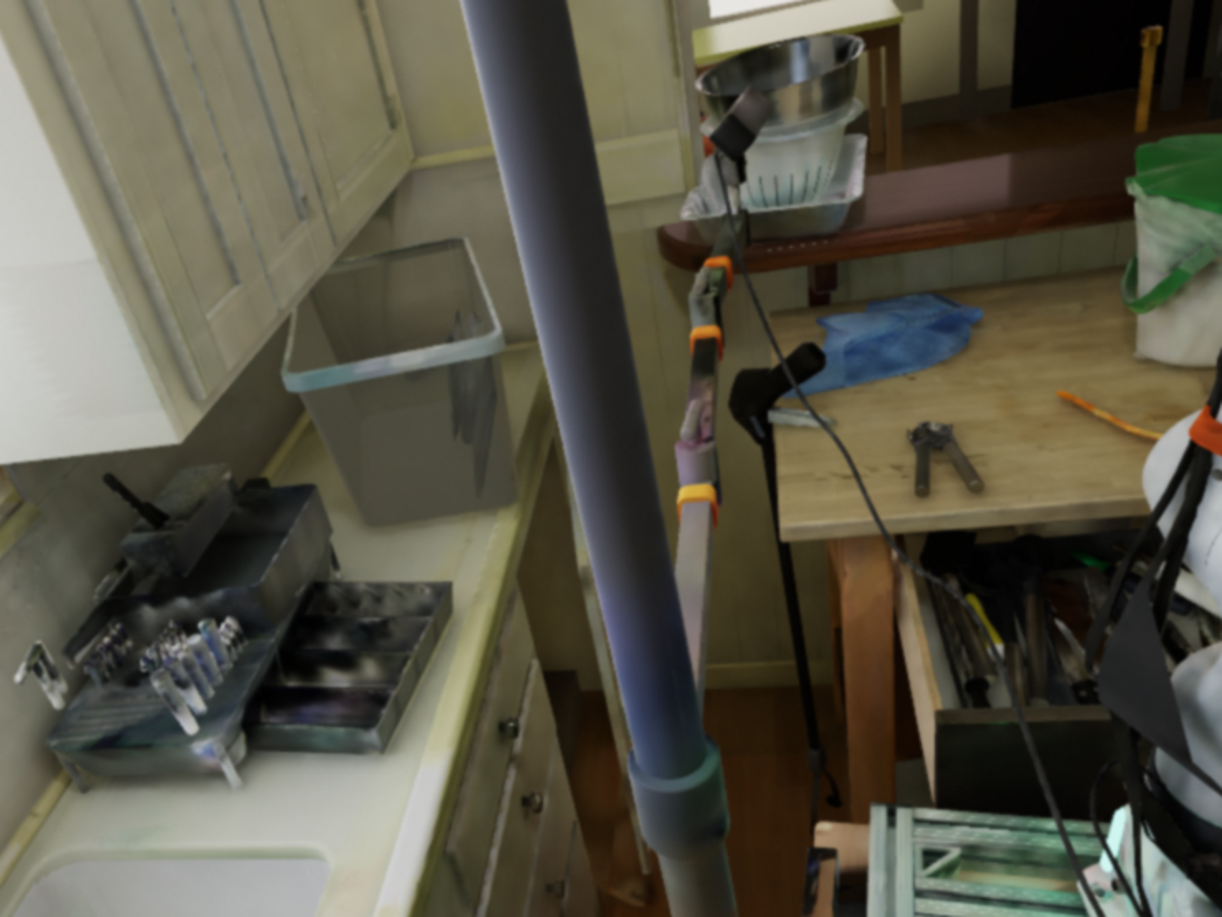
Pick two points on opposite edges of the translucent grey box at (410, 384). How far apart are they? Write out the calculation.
Real size ~ 25.3 cm
Edge pixels: (305, 406), (501, 366)
Size in the image = sqrt((501 - 305)**2 + (406 - 366)**2) = 200 px
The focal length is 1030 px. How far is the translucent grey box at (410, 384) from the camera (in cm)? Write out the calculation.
Distance from the camera = focal length * real size / size in the image = 1030 * 25.3 / 200 = 130.3 cm
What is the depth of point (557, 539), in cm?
215.8
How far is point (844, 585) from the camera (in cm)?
130.1
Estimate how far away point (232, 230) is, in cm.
106.9
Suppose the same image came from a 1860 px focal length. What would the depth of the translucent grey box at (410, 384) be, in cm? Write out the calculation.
Distance from the camera = focal length * real size / size in the image = 1860 * 25.3 / 200 = 235.3 cm
